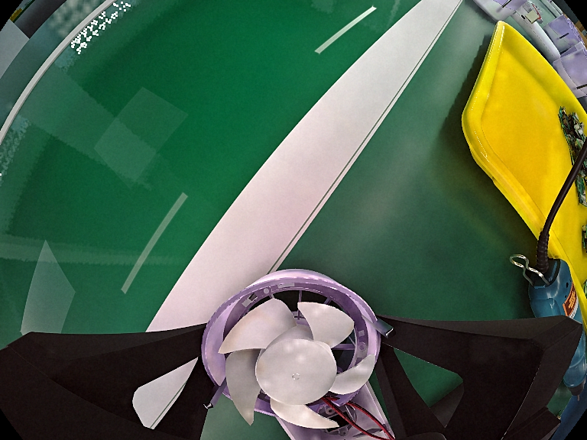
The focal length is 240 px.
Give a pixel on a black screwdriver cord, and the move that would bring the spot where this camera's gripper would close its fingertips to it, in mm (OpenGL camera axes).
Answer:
[551,216], offset (140, 50, 15)

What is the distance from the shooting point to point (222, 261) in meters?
0.118

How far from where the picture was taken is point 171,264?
122mm

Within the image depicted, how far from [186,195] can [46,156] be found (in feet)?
0.606

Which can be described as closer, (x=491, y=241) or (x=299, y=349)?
(x=299, y=349)

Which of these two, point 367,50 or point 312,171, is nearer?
point 312,171

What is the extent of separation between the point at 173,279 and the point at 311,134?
0.113 metres

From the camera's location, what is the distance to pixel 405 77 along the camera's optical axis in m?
0.137

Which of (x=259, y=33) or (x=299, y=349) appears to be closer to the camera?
(x=299, y=349)

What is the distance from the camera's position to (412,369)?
0.107 meters

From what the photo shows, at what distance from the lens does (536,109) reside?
0.437 ft

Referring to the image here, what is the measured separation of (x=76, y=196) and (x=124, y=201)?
0.057m

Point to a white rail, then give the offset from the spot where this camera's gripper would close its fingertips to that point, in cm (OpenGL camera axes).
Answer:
[356,109], offset (3.7, 11.5, -4.1)

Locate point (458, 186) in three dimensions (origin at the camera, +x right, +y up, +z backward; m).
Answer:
(0.103, 0.021, -0.124)

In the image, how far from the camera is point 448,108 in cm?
13.4

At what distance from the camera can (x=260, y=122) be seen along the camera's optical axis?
0.135m

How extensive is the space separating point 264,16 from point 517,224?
26.1 centimetres

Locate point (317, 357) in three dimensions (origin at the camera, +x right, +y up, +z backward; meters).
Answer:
(0.007, -0.041, -0.064)

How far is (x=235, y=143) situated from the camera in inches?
5.23
